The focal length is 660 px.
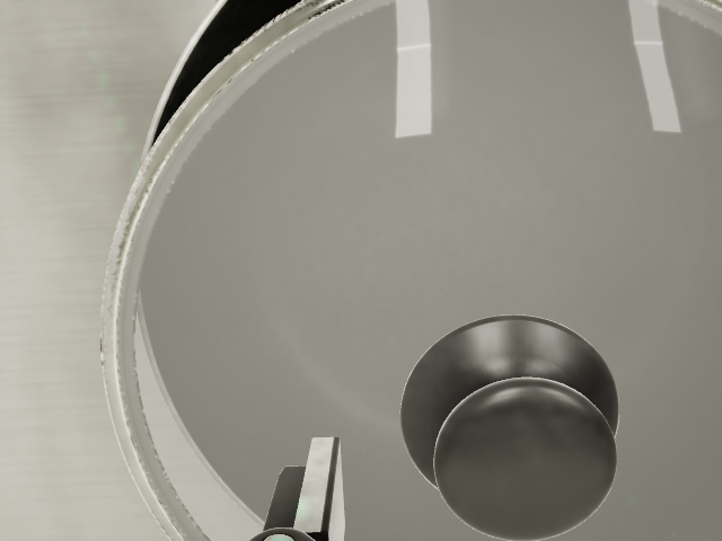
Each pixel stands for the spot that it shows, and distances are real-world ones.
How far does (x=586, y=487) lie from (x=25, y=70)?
287 mm

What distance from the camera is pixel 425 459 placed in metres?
0.180

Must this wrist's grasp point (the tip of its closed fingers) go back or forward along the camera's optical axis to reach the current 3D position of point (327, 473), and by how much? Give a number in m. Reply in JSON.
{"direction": "back", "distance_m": 0.031}

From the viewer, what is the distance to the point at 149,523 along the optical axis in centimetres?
34.1

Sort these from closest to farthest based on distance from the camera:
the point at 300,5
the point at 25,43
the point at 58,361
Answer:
the point at 300,5, the point at 25,43, the point at 58,361

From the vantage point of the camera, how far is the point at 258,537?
10.4 centimetres

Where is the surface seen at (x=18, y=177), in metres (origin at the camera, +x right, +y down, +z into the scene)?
(-0.160, -0.044, 0.307)

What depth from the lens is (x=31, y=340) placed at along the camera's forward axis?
323 millimetres

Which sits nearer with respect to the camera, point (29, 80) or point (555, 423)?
point (555, 423)

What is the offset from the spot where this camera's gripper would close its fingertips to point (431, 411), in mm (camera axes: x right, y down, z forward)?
(-20, -5, 15)

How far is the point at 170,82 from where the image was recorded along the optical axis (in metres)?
0.193

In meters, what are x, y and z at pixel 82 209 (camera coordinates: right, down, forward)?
(-0.131, -0.029, 0.309)

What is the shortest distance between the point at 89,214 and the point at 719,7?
265mm

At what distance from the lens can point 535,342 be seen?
6.63 inches

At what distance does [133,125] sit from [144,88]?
1.8 cm

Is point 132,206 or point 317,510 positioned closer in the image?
point 317,510

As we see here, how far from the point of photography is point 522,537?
0.159 m

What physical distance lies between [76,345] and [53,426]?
4.6 cm

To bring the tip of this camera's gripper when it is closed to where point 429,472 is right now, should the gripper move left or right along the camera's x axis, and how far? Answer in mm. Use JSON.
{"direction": "left", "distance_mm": 20}

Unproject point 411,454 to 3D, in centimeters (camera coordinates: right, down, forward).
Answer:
(1.4, 5.1, 18.1)

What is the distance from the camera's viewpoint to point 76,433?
332mm

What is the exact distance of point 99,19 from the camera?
0.956 ft

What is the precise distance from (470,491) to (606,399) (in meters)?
0.046

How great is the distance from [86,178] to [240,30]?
0.427 feet

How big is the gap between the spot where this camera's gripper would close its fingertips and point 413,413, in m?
0.030

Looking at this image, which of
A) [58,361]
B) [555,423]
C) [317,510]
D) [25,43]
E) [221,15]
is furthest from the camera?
[58,361]

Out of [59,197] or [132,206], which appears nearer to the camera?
[132,206]
